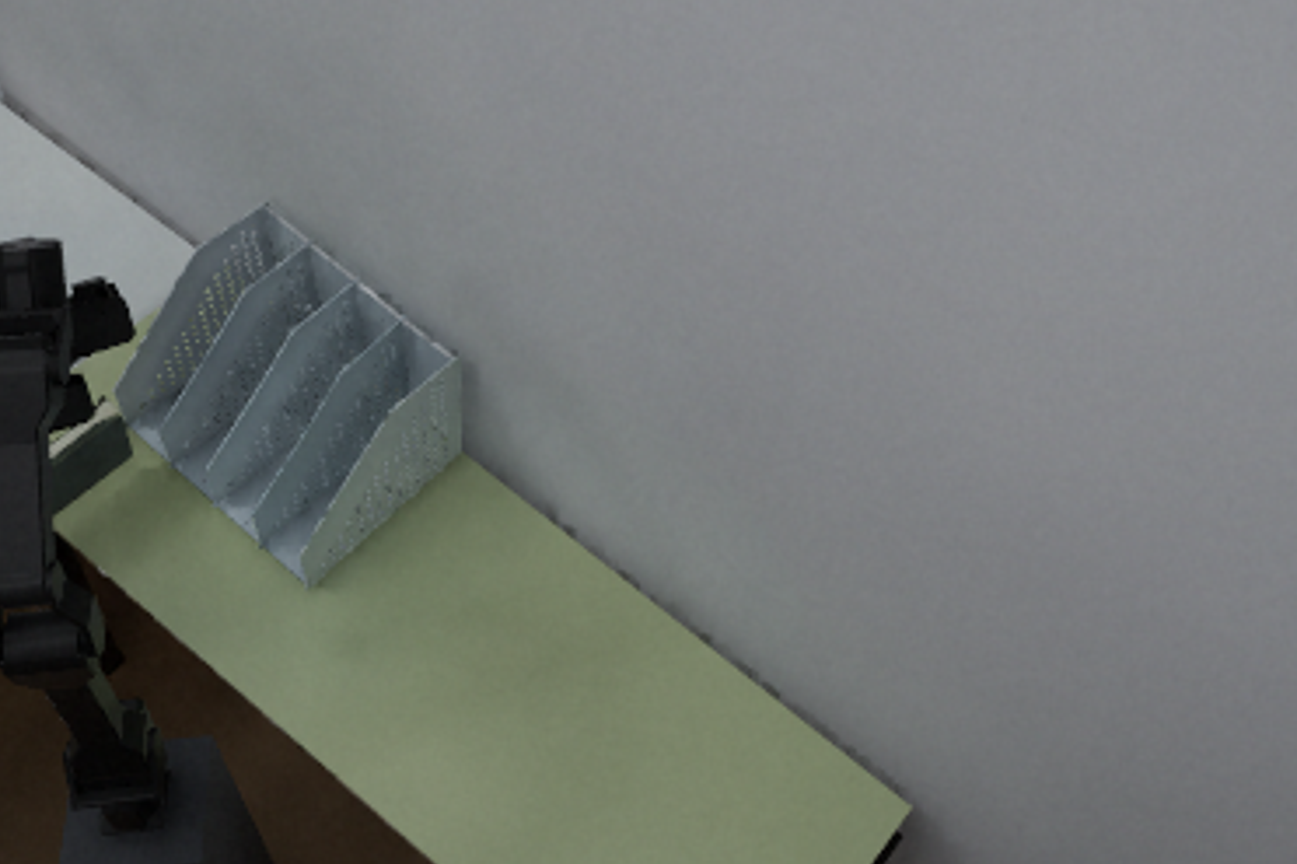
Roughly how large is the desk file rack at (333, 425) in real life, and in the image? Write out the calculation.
Real span ≈ 38.2 cm
Opposite edges: (174, 286), (408, 497)
Span in the image = √((408 - 174)² + (497 - 286)²) = 315 px
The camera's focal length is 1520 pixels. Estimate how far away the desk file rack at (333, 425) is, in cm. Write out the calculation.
Depth = focal length · real span / span in the image = 1520 · 38.2 / 315 = 184.3 cm
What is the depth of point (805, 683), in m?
1.848
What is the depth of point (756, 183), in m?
1.267
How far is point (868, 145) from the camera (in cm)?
115.0
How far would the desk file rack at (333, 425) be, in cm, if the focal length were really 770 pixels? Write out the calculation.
Depth = focal length · real span / span in the image = 770 · 38.2 / 315 = 93.4 cm
